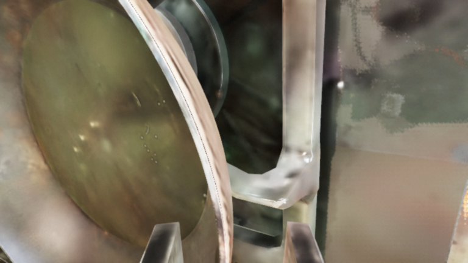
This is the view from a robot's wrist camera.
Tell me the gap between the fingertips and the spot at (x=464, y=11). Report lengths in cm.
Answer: 12cm
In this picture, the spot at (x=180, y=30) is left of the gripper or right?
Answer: left
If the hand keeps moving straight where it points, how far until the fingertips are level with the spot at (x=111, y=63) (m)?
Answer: 0.06m
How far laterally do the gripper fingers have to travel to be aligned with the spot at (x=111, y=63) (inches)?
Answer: left by 2in
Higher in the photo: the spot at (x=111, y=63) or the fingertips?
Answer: the spot at (x=111, y=63)
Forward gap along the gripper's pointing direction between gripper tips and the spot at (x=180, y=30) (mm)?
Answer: 100mm
